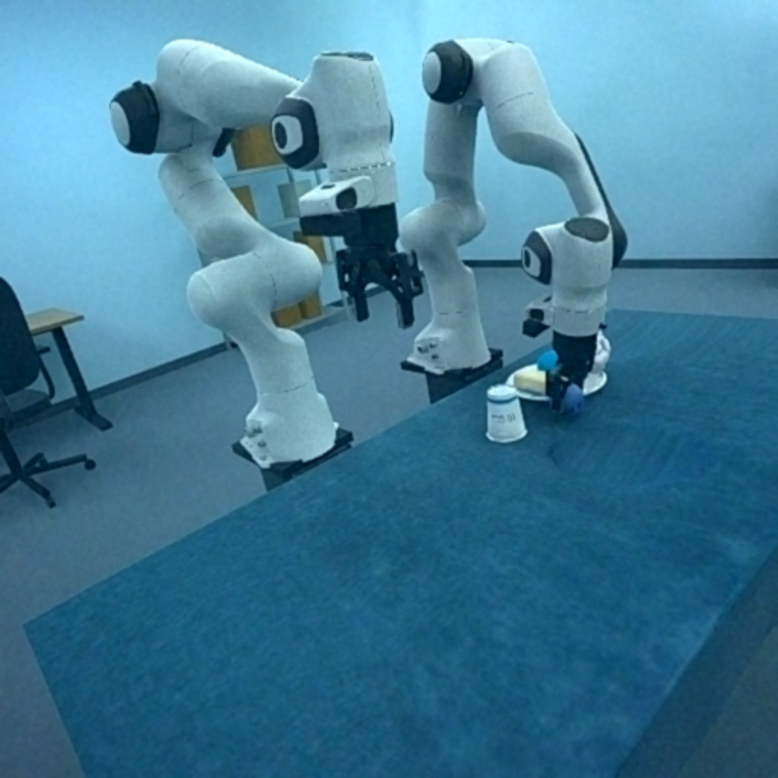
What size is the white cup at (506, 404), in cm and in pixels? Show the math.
Real size ~ 10.5 cm
Edge pixels: (506, 384), (506, 442)
Size in the image = 442 - 384 = 58 px
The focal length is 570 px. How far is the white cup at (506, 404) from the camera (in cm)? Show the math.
Depth = focal length * real size / size in the image = 570 * 10.5 / 58 = 103.2 cm
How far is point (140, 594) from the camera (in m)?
0.809
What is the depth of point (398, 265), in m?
0.721
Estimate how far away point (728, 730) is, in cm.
120.4
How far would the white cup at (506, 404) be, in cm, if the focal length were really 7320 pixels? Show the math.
Depth = focal length * real size / size in the image = 7320 * 10.5 / 58 = 1325.2 cm
